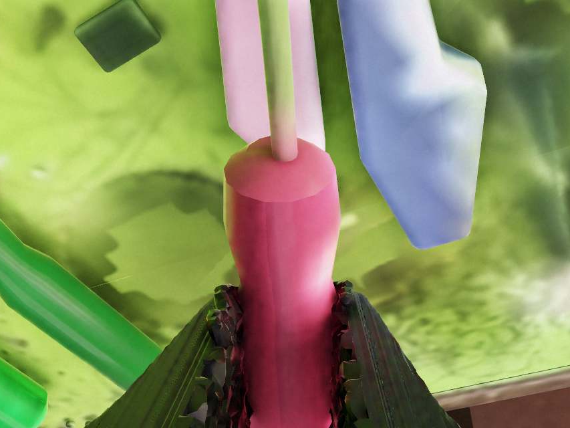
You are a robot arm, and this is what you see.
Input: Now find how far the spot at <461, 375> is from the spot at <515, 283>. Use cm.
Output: 4.7 cm.
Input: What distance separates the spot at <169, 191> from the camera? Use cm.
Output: 17.8 cm.
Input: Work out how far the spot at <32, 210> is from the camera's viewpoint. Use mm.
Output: 184 mm.
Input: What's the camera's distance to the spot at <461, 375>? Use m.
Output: 0.230 m.
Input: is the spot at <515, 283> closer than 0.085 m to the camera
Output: No.
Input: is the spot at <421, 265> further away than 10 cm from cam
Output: Yes.
